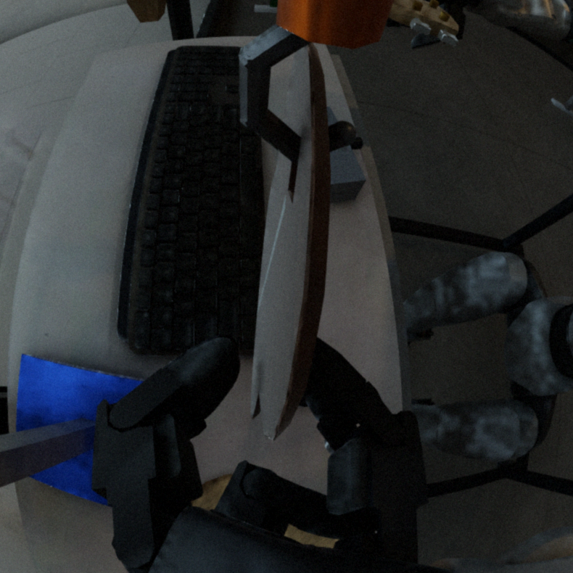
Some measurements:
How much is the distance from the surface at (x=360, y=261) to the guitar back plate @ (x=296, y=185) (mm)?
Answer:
248mm
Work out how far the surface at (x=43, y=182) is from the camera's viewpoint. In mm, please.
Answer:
275mm
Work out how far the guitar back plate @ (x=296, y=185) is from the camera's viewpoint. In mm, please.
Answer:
54mm
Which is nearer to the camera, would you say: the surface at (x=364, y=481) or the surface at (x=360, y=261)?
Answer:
The surface at (x=364, y=481)
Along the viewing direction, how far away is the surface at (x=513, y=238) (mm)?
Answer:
1006mm
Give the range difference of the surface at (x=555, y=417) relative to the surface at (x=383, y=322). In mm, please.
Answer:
758mm
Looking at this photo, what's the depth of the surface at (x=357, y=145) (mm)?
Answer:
291mm
